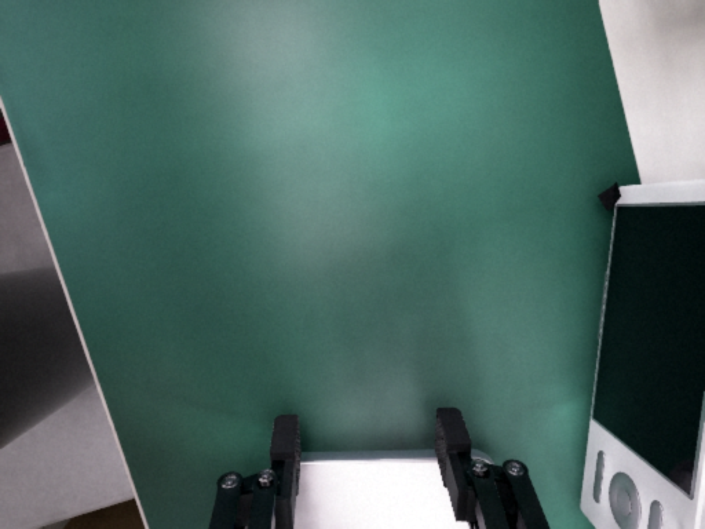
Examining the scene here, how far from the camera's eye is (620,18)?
0.581ft

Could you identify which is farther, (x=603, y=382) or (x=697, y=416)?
(x=603, y=382)

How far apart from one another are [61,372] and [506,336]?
488 mm

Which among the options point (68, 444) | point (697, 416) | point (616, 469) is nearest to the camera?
point (697, 416)

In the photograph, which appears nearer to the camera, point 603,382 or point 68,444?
point 603,382

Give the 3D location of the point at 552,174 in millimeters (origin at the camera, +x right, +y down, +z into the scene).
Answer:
(69, -31, 181)

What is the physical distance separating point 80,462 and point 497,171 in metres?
0.689

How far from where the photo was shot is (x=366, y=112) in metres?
0.177

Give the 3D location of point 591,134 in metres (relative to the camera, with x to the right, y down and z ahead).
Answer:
(0.082, -0.045, 0.180)

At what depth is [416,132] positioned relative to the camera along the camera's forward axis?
178 mm

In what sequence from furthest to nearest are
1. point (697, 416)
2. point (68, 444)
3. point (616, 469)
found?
point (68, 444)
point (616, 469)
point (697, 416)

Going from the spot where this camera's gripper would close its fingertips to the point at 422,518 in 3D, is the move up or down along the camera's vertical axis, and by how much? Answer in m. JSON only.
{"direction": "down", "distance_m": 0.028}

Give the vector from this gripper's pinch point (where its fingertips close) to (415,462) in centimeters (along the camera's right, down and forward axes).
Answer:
(1.6, 0.8, 0.2)

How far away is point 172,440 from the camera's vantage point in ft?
0.606

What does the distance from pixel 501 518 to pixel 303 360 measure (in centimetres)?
8.0

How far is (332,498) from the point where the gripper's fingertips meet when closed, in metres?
0.024

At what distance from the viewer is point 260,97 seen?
0.176 meters

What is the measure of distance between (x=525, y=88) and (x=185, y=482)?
0.594 feet

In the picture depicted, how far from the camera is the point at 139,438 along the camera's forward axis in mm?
184

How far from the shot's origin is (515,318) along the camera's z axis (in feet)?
0.607

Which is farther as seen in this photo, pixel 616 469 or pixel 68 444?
pixel 68 444

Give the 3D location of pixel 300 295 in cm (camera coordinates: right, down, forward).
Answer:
(-1.8, 1.1, 18.2)

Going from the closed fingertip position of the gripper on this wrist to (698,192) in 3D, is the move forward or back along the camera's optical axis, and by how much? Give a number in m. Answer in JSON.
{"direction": "back", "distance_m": 0.040}

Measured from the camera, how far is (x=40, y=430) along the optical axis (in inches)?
26.09

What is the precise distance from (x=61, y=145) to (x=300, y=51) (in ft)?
0.281

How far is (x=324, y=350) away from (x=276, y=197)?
5.5 centimetres

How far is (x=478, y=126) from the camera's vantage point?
0.179 metres
